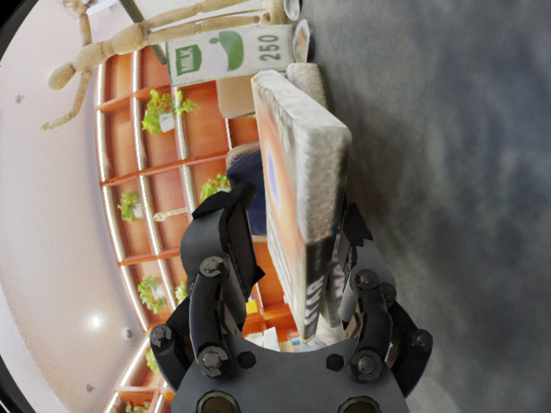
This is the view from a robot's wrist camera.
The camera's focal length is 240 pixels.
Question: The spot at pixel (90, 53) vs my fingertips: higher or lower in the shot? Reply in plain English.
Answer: In the shot, the spot at pixel (90, 53) appears higher than the fingertips.

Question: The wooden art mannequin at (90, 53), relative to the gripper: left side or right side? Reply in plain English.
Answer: Left.

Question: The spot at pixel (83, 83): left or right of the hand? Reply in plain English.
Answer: Left for the spot at pixel (83, 83).

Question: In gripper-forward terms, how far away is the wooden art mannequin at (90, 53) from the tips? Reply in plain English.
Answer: 161 millimetres or so.

